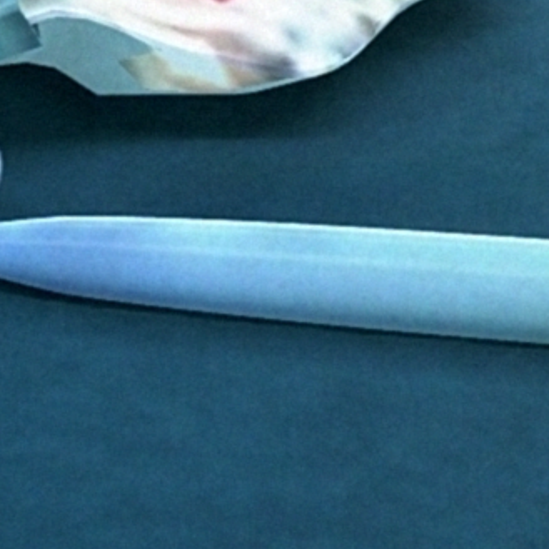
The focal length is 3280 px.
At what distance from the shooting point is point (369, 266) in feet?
1.455

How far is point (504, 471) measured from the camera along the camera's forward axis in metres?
0.424

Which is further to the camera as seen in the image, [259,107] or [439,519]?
[259,107]

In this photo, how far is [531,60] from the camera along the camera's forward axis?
52.5 cm

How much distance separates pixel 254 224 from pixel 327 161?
4.4 cm

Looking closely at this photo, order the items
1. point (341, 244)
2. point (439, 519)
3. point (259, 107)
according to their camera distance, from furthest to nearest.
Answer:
point (259, 107), point (341, 244), point (439, 519)

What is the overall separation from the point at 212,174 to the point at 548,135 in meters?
0.056

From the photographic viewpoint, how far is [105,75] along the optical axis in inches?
19.22

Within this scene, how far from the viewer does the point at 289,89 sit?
0.507 m

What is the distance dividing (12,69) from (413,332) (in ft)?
0.290

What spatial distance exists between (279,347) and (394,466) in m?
0.030

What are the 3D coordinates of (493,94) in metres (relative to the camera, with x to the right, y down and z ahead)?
(0.034, -0.028, 0.513)

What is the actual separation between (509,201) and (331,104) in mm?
36

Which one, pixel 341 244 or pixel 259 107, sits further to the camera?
pixel 259 107

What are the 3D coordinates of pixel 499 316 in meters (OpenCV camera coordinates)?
(0.031, 0.006, 0.446)

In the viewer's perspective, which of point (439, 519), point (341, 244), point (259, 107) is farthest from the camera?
point (259, 107)

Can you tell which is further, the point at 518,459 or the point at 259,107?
the point at 259,107

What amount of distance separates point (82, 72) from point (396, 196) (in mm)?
51

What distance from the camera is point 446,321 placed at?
0.446 metres

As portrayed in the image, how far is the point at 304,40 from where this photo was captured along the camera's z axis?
0.482 m

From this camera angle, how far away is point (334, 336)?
447 mm

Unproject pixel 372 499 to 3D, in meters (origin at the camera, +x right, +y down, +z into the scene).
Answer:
(0.012, 0.028, 0.415)

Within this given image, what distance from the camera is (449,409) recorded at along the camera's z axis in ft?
1.426
